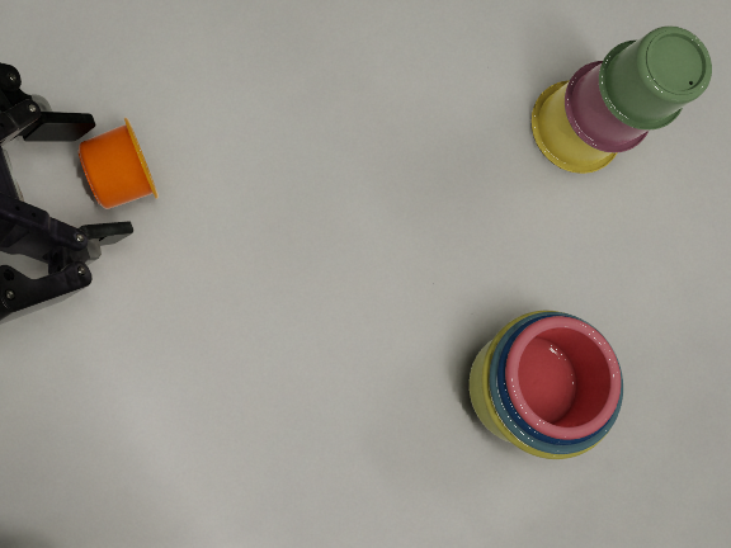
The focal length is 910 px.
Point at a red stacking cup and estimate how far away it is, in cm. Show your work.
Pixel: (551, 381)
Edges: (519, 334), (606, 421)
Apparent span = sqrt((606 - 519)**2 + (421 - 334)**2) = 123 px
True span ~ 6.9 cm
Depth = focal length * true span / apparent span = 910 * 6.9 / 123 = 51.0 cm
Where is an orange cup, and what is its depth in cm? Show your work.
Pixel: (109, 179)
Edges: (101, 133), (129, 201)
Apparent span = sqrt((129 - 101)**2 + (201 - 133)**2) = 74 px
True span ~ 4.1 cm
Depth = focal length * true span / apparent span = 910 * 4.1 / 74 = 50.4 cm
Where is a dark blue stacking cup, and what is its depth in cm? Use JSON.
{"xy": [517, 415], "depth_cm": 50.9}
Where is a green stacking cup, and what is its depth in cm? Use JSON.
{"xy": [668, 70], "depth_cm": 50.2}
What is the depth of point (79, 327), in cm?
53.6
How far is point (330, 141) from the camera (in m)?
0.583
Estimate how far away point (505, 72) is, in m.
0.612
